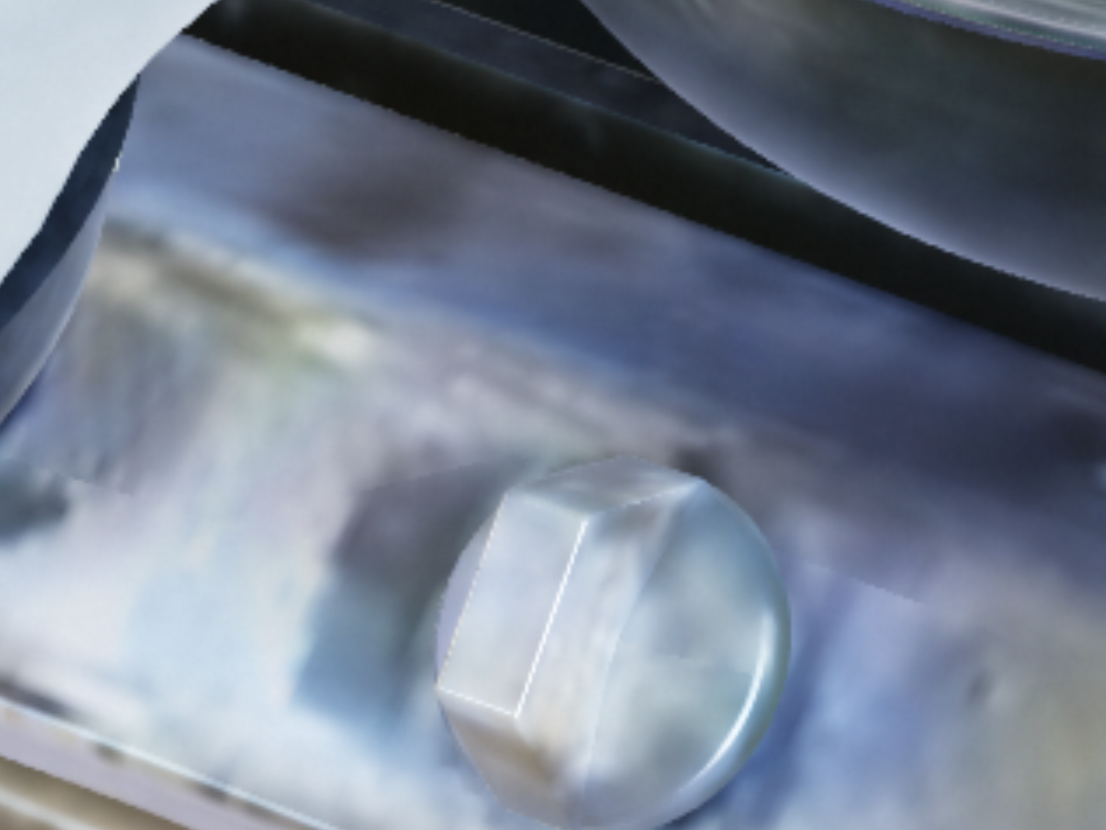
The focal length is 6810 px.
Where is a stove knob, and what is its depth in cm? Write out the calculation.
Location: (558, 625)
Edges: (551, 826), (670, 470)
Size in the image = sqrt((670 - 551)^2 + (826 - 470)^2) = 375 px
Actual size: about 4.9 cm
Depth = focal length * actual size / size in the image = 6810 * 4.9 / 375 = 89.0 cm
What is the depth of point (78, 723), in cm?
93.0
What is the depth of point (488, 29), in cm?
98.3
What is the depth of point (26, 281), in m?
0.479
